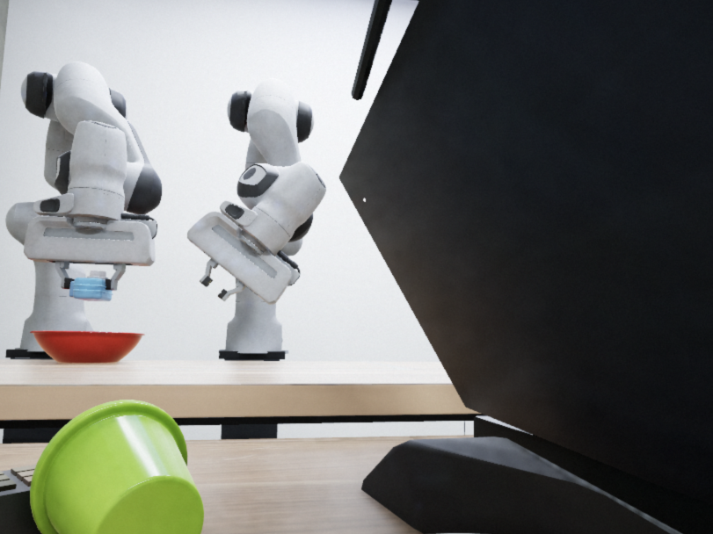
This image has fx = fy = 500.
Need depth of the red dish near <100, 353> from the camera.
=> About 805 mm.
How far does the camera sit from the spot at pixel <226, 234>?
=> About 920 mm.
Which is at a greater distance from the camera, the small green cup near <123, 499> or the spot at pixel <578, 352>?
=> The spot at pixel <578, 352>.
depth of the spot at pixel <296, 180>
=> About 927 mm.
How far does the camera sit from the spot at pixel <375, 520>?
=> About 184 mm.
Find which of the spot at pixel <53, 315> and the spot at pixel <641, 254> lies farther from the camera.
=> The spot at pixel <53, 315>.
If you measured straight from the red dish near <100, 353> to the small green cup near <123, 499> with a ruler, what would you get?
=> About 772 mm.
